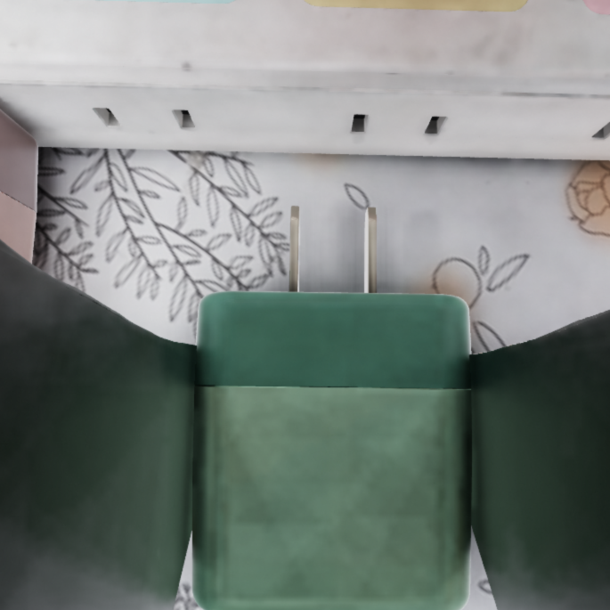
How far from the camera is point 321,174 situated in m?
0.121

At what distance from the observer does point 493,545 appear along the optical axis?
8.3cm

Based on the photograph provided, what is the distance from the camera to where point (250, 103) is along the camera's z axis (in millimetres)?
98

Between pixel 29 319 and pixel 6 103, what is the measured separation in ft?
0.243

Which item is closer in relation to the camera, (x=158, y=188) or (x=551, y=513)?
(x=551, y=513)

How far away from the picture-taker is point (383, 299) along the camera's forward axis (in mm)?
91

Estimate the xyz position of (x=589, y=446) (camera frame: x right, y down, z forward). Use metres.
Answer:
(0.025, 0.012, 0.054)

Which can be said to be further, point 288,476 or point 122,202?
point 122,202

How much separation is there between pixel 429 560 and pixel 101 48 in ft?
0.283

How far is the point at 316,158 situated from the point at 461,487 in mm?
66

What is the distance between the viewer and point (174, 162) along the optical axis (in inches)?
4.76

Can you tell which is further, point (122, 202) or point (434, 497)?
point (122, 202)

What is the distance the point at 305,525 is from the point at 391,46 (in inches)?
2.73

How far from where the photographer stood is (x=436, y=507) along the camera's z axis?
87 mm

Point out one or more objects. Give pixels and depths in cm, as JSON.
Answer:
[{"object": "green plug", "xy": [354, 438], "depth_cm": 8.8}]

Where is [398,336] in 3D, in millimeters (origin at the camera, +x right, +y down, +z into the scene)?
(13, 4, 90)

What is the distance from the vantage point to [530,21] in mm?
92

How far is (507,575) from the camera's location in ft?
0.254
